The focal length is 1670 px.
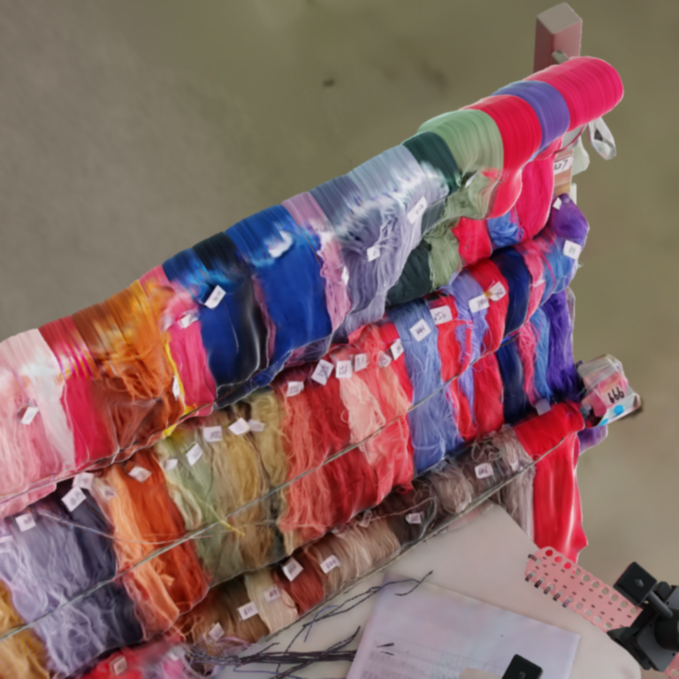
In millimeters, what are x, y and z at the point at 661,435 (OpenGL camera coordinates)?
(687, -204, -3552)

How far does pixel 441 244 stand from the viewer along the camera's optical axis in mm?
2122

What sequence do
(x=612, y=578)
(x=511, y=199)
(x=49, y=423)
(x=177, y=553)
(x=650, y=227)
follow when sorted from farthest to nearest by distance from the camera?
(x=650, y=227)
(x=612, y=578)
(x=177, y=553)
(x=511, y=199)
(x=49, y=423)

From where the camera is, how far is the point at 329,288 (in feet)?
6.361

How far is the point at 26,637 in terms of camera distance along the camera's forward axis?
7.098ft

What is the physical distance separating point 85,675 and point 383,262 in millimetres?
755

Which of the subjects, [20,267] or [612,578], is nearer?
[612,578]

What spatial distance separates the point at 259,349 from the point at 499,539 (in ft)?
2.071

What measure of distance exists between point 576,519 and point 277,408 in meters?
0.784

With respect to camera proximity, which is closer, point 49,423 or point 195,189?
point 49,423

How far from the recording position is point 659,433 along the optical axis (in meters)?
3.554

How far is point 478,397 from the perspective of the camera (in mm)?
2346

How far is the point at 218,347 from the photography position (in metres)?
1.934

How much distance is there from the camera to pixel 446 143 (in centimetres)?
191.1

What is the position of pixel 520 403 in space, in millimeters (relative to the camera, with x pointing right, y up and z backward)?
(263, -93, -2428)

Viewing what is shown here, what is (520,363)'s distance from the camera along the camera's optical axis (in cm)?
236.2

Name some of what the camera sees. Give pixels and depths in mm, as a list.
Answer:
- looped strip (600, 138): 2185 mm
- thread rack (554, 24): 2011 mm

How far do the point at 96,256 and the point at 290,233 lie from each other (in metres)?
2.086
